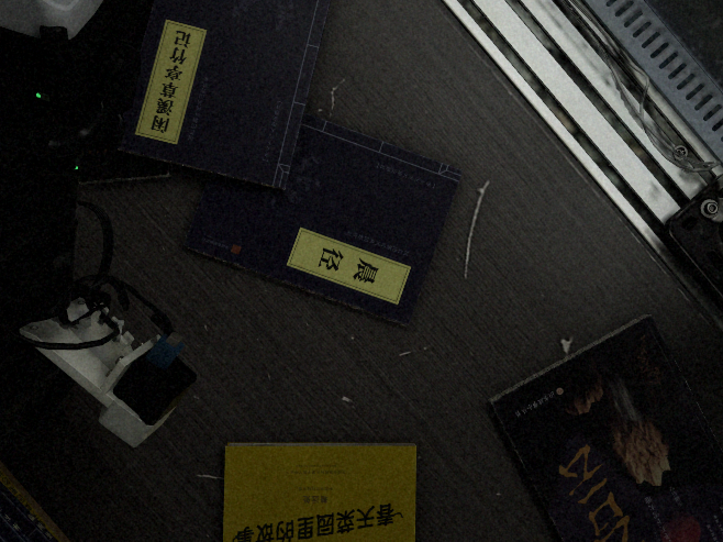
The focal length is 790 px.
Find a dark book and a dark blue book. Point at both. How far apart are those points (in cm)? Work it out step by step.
Dark book: at (594, 433), depth ~ 61.6 cm
Dark blue book: at (221, 114), depth ~ 59.8 cm
Gap across the image ~ 37.7 cm
Depth gap = 61.6 - 59.8 = 1.8 cm
Distance = sqrt(gap across the image**2 + depth gap**2) = sqrt(37.7**2 + 1.8**2) = 37.7 cm
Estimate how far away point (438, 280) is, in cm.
62.7
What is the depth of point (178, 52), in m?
0.598
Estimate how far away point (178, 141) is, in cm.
59.1
